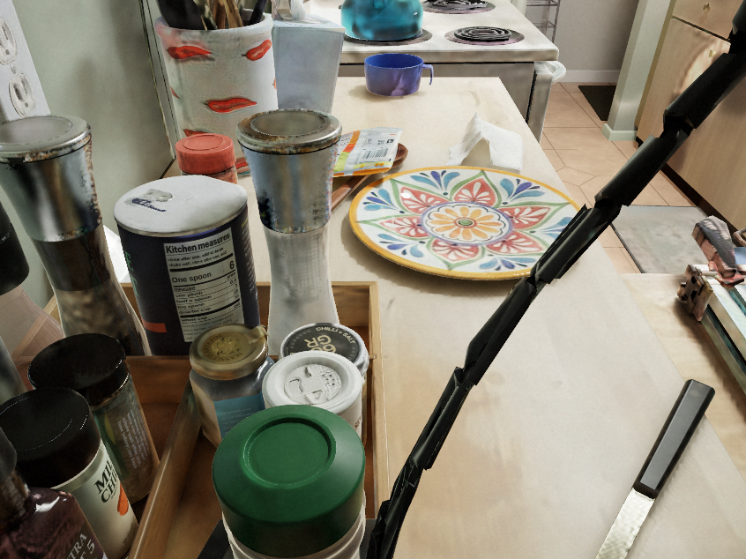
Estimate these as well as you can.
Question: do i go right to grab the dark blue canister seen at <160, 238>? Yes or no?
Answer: No

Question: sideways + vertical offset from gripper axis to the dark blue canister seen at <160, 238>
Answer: 10 cm left and 12 cm up

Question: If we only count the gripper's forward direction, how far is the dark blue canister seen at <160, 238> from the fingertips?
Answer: About 17 cm

